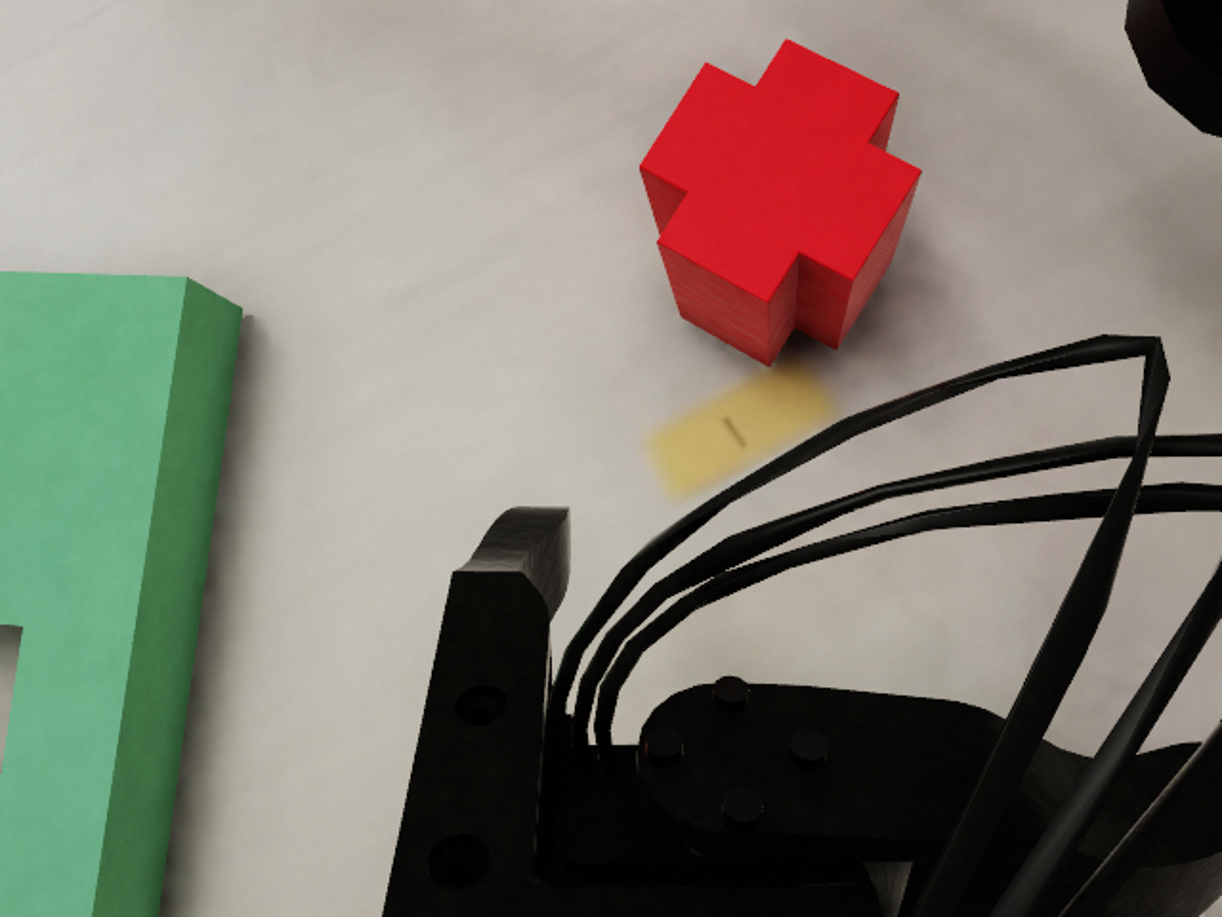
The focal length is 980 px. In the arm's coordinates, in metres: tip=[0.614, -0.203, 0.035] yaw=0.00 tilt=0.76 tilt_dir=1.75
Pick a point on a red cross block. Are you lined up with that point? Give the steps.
Red cross block: at (757, 239)
Where the gripper would land if lowered vertically: (700, 545)
Gap right in the picture ≈ 0.012 m
Gap up in the picture ≈ 0.045 m
Picture right, in the arm's axes = (cos(yaw), sin(yaw)) = (cos(0.00), sin(0.00)) = (1.000, 0.000)
Picture up, in the arm's axes = (-sin(yaw), cos(yaw)) = (0.000, 1.000)
Move = gap right * picture right + gap up * picture up = 0.012 * (1.000, 0.000) + 0.045 * (0.000, 1.000) = (0.012, 0.045) m
New position = tip + move = (0.614, -0.203) + (0.012, 0.045) = (0.626, -0.158) m
Distance to move = sqrt(0.012^2 + 0.045^2) = 0.047 m
Lined up (within 0.02 m)? 0.047 >= 0.02, so no
